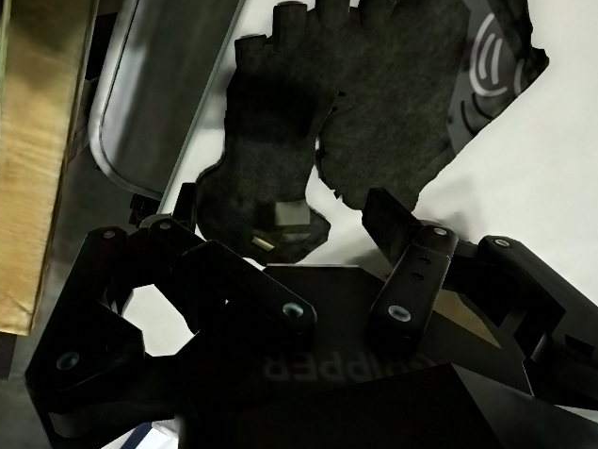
Let me know the depth of the black glove at x=294, y=60. Measure in cm. Answer in JSON.

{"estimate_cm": 19.0}

am i right that the surface at x=123, y=175 is further from camera than the surface at x=61, y=108
Answer in JSON.

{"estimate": true}

Compared with the surface at x=135, y=279, is the surface at x=460, y=58 closer to the camera? Answer in JSON.

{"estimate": false}

I want to know how far the surface at x=283, y=371 is from the camera. Measure in cm. Answer in JSON.

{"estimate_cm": 7.3}

